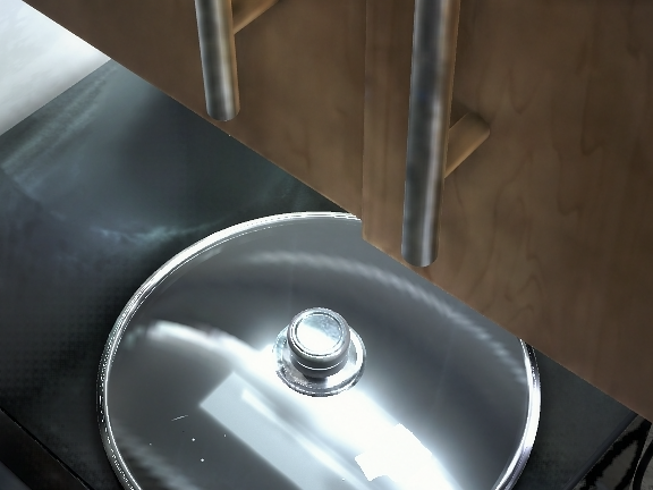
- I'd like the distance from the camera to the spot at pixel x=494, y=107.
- The spot at pixel x=494, y=107 lies at roughly 386 millimeters from the camera.
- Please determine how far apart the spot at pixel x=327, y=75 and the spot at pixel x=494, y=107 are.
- A straight line from the spot at pixel x=327, y=75 to the spot at pixel x=494, y=107 would be 79 millimeters long.
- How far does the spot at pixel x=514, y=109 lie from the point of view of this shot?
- The camera is separated from the spot at pixel x=514, y=109 by 380 millimeters.
